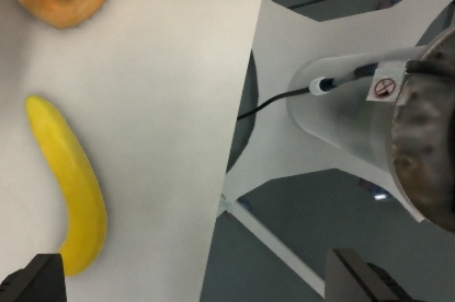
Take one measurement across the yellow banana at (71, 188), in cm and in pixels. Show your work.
True size ≈ 16.3 cm
Edge pixels: (53, 106), (89, 265)
Size in the image = √((89 − 53)² + (265 − 106)²) = 163 px
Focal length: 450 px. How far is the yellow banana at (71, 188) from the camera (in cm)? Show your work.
Distance from the camera = focal length × true size ÷ size in the image = 450 × 16.3 ÷ 163 = 45.0 cm
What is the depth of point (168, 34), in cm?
43.0
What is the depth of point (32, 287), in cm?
12.1
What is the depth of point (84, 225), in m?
0.446
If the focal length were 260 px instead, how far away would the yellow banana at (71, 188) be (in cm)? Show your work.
Distance from the camera = focal length × true size ÷ size in the image = 260 × 16.3 ÷ 163 = 26.0 cm
